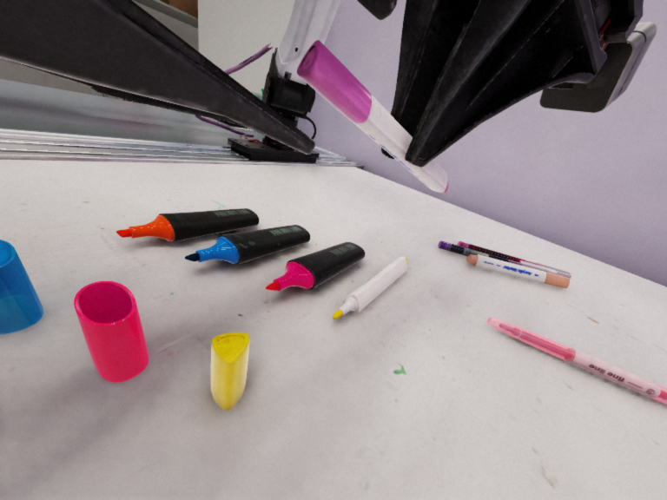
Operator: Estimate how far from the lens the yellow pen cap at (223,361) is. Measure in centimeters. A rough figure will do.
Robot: 8 cm
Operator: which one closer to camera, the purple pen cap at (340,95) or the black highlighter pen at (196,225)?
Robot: the purple pen cap
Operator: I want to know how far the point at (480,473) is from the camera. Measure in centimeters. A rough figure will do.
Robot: 10 cm
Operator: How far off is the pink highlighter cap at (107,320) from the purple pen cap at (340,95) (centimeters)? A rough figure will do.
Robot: 11 cm
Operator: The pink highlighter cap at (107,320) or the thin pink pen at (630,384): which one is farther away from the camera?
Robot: the thin pink pen
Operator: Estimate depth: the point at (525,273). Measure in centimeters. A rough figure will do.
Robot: 28 cm
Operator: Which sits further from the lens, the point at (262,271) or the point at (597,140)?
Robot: the point at (597,140)
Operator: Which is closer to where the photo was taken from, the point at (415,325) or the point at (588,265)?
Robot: the point at (415,325)
